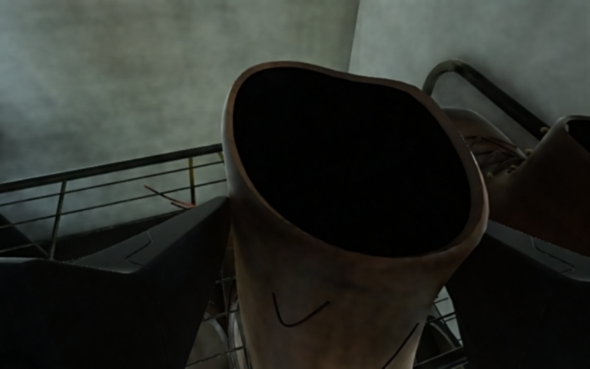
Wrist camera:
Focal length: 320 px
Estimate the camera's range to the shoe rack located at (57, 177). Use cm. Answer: about 34.0 cm
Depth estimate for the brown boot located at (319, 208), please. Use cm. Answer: about 26.4 cm
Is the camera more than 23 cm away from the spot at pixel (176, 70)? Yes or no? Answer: yes
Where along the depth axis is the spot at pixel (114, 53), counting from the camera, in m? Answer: about 0.513 m
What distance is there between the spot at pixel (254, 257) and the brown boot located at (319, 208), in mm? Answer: about 178 mm
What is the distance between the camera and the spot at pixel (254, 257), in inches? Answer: about 3.5 in
